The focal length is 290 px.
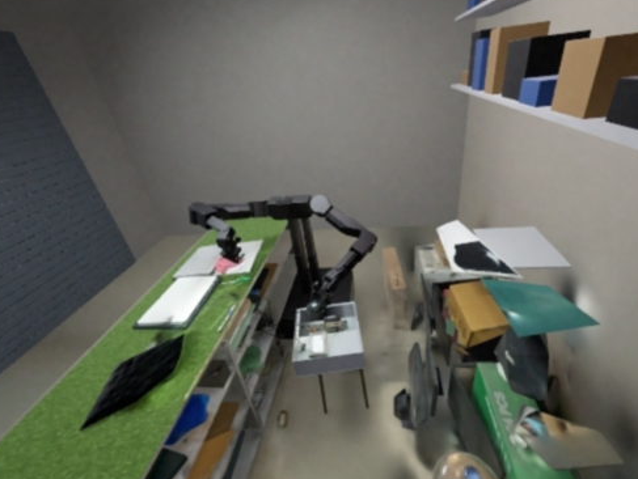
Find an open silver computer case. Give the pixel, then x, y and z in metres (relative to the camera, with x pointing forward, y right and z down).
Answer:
(351, 354), at (1.428, 0.161, 0.557)

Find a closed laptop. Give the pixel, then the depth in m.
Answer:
(194, 289), 1.639 m

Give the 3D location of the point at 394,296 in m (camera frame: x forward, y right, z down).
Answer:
(2.028, 0.532, 0.401)

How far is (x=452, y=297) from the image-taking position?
180.8cm

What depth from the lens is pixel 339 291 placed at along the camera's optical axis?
7.524 feet

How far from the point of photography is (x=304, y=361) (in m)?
1.447

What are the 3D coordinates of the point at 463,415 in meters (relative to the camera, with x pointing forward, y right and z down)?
(1.464, 0.731, 0.894)

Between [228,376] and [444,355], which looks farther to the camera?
[444,355]

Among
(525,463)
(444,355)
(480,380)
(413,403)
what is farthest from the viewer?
(444,355)

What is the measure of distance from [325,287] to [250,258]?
59.9cm

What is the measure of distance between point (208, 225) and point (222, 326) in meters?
0.584

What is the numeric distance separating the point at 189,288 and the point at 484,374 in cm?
156.2

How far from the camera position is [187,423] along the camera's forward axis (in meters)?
1.251

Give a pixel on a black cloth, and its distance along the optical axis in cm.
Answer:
(127, 376), 122.9 cm

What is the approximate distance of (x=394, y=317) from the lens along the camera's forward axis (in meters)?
2.127

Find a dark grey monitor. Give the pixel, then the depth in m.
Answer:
(417, 419), 1.400 m

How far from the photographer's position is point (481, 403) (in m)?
1.388

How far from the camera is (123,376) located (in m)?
1.233

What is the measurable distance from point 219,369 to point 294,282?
115.7cm

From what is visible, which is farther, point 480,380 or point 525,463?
point 480,380

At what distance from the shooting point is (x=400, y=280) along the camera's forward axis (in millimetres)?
2068
